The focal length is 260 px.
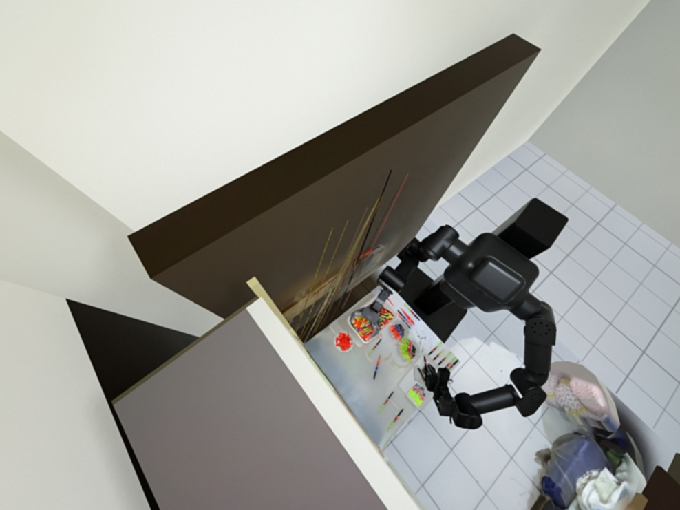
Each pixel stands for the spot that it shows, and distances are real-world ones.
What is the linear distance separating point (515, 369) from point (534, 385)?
9.3 cm

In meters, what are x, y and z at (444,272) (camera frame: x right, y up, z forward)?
(0.461, -0.075, 1.146)

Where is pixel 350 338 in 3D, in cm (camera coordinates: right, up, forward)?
(6.0, -44.6, 138.6)

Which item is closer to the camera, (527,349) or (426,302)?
(527,349)

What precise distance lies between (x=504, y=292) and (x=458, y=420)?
1.937 feet

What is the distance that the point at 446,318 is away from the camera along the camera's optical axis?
2.02 m

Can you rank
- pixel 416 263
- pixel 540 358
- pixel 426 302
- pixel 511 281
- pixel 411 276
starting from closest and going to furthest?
pixel 511 281 < pixel 540 358 < pixel 416 263 < pixel 426 302 < pixel 411 276

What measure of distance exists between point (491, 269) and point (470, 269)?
0.365 ft

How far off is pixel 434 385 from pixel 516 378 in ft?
1.07

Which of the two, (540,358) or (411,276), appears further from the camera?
(411,276)

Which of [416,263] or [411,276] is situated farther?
[411,276]

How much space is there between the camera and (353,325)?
4.754 ft

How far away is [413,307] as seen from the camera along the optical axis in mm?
2039

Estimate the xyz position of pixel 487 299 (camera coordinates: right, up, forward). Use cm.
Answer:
(57.2, -17.0, 101.5)

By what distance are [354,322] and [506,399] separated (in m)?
0.75

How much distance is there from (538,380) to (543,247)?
519mm

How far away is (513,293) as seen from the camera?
86.2cm

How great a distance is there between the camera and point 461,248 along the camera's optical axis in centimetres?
102.6

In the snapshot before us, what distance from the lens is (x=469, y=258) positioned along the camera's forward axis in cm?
99.6

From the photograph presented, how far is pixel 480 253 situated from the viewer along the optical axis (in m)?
1.00

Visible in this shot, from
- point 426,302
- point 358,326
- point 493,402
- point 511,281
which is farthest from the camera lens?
point 426,302

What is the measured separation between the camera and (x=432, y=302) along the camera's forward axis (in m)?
1.82

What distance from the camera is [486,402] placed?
1083 mm
